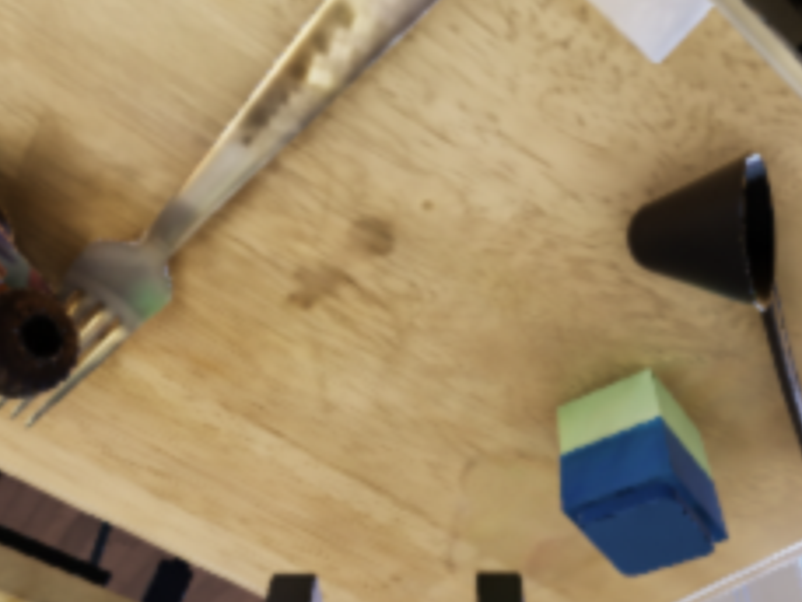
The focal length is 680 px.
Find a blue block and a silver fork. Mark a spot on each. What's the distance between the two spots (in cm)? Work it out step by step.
Blue block: pixel (642, 488), depth ≈ 17.5 cm
Silver fork: pixel (341, 43), depth ≈ 15.3 cm
Offset across the image ≈ 12.9 cm
Depth offset = 17.5 - 15.3 = 2.2 cm
Distance = sqrt(offset across the image^2 + depth offset^2) = sqrt(12.9^2 + 2.2^2) = 13.1 cm
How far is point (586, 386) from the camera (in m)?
0.209
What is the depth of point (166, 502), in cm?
26.8
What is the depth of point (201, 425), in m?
0.240
